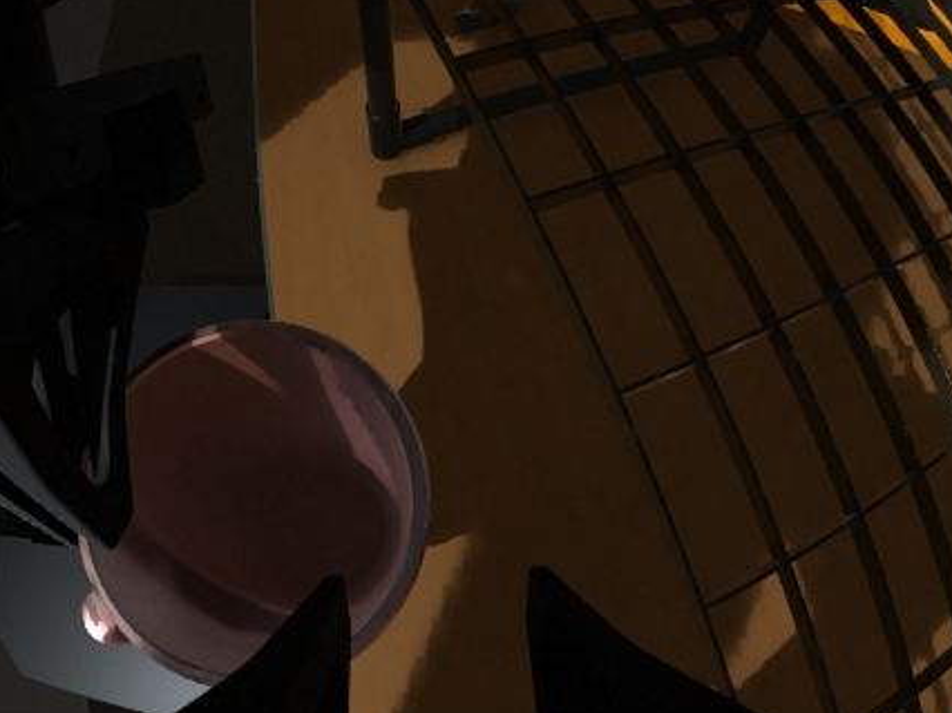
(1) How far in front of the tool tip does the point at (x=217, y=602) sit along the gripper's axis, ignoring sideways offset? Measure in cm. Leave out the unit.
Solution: 4.8
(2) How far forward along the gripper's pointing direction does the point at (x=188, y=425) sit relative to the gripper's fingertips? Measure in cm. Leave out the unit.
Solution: 7.2
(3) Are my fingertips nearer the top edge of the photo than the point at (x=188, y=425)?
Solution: no
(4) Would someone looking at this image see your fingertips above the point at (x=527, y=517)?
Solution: no
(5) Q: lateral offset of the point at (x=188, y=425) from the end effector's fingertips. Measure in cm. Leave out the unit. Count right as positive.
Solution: -7.0
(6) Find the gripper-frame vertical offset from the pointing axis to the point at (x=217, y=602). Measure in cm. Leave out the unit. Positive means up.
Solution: -5.3
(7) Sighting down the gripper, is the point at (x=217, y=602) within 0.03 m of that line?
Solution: no
